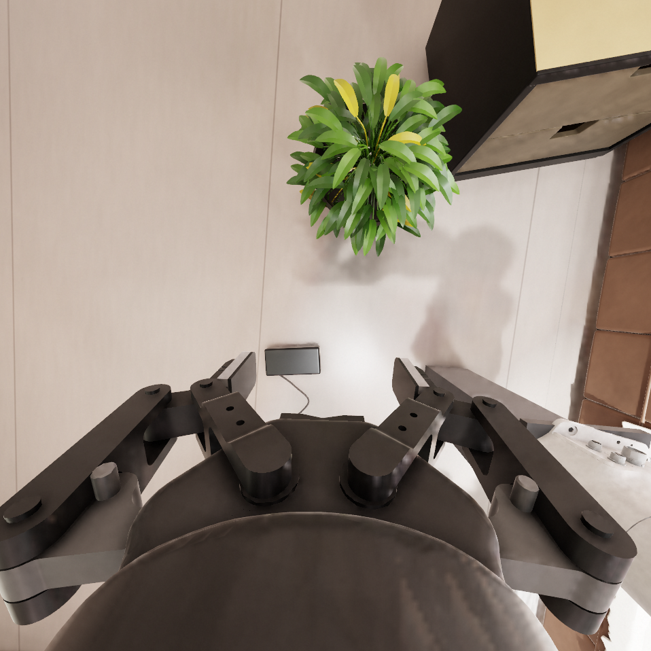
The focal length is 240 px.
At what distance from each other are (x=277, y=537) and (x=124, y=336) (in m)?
1.074

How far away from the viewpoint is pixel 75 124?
80.1 cm

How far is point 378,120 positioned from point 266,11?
2.112 feet

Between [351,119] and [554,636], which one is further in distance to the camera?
[554,636]

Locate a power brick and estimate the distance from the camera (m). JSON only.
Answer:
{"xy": [274, 357], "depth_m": 0.796}

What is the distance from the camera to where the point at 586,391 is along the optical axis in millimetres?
741

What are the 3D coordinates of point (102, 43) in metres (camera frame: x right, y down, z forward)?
(-0.692, -0.882, 0.774)

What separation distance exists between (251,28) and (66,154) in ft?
2.344

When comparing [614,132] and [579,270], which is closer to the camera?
[614,132]

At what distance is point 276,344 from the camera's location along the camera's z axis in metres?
0.833

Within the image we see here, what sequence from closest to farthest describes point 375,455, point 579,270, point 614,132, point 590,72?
point 375,455, point 590,72, point 614,132, point 579,270

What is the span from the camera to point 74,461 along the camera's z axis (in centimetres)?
6.7

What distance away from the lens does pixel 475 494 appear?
2.776 ft

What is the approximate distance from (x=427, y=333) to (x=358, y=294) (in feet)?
0.876

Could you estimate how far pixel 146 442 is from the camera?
0.100 m

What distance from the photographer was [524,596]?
865mm

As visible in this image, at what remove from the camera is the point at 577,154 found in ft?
2.243

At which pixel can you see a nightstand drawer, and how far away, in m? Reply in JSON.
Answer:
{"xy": [579, 135], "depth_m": 0.592}

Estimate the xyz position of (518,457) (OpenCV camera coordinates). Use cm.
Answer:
(5.8, 4.0, 7.1)
